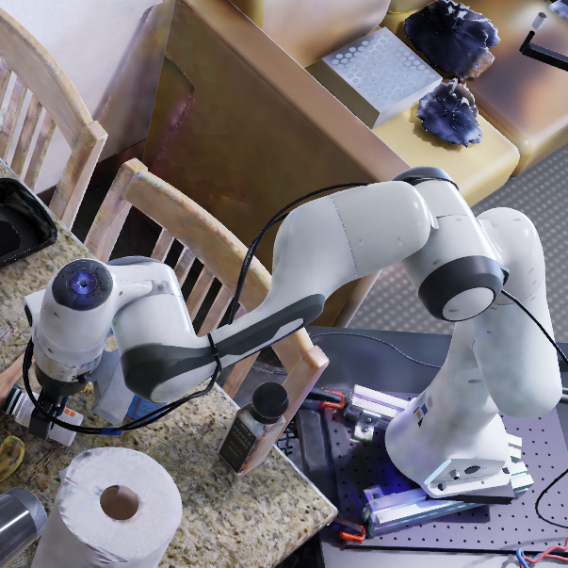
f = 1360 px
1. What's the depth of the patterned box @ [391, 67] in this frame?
around 10.9 feet
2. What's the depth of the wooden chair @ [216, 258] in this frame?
around 7.1 feet
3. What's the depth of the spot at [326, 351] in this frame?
around 8.0 feet
